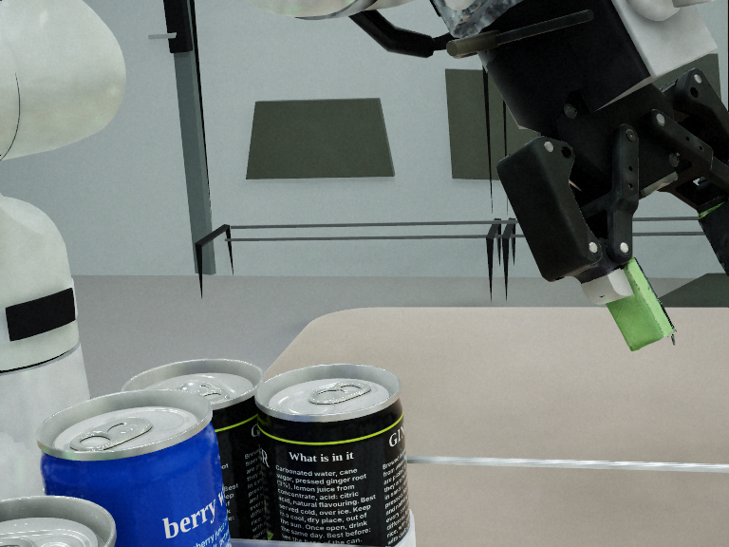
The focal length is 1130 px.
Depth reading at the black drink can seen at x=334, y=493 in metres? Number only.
0.380
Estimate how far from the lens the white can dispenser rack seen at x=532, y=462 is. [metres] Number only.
0.428
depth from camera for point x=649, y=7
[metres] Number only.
0.484
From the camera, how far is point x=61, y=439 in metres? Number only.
0.334
